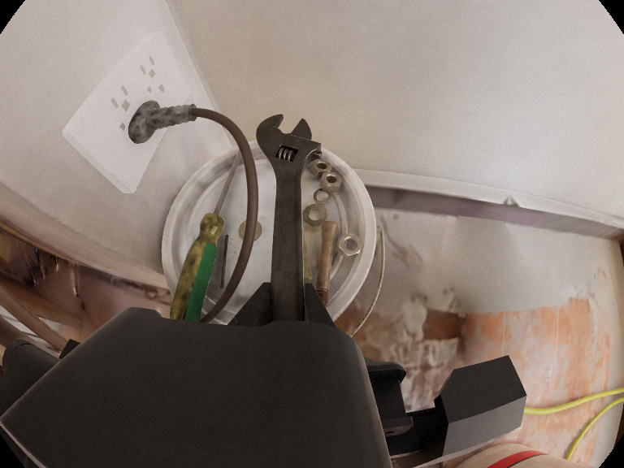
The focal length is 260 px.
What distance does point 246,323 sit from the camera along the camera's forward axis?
108mm

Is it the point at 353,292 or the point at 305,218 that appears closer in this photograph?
the point at 353,292

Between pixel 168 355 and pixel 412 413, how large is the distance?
94 millimetres

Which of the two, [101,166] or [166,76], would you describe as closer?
[101,166]

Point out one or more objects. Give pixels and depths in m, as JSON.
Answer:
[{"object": "brown metal rod", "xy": [328, 226], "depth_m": 0.180}, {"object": "loose nut", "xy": [344, 236], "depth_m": 0.180}, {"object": "dark adjustable wrench", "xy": [292, 160], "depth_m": 0.176}, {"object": "dark power cord", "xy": [152, 116], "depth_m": 0.136}, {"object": "white wall socket", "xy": [113, 147], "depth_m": 0.123}, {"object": "green handled screwdriver", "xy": [184, 302], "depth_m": 0.152}]

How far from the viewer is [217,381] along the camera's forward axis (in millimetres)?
22

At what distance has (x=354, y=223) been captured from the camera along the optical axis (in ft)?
0.644

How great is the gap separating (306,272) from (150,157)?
0.481 ft

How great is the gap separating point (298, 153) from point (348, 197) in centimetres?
5.7

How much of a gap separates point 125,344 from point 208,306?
0.557ft

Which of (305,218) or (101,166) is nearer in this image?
(101,166)

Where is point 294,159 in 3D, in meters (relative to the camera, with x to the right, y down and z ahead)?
(-0.012, -0.052, 0.173)

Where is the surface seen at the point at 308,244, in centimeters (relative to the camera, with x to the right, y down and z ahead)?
(-0.3, 0.8, 19.0)

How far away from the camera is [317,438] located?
1.6cm

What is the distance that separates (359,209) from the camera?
19.3cm

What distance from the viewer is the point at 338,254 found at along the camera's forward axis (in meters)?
0.184

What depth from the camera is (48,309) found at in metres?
0.294

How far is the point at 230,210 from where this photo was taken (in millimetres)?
207
